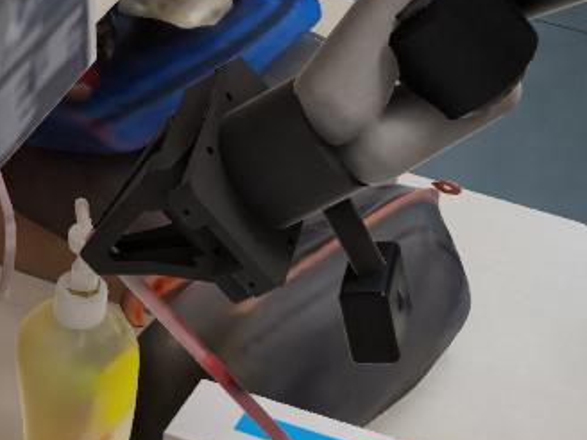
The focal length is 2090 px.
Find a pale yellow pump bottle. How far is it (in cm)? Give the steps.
Position in the image: (97, 410)
Edge pixels: (21, 400), (135, 400)
Apparent size = 135 - 21 = 114 px
Physical size: about 6.7 cm
Depth = focal length * physical size / apparent size = 2090 * 6.7 / 114 = 122.8 cm
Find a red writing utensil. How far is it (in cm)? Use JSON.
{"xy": [145, 292], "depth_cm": 97.9}
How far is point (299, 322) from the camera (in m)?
1.190
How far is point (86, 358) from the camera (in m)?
1.148
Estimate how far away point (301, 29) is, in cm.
133.5
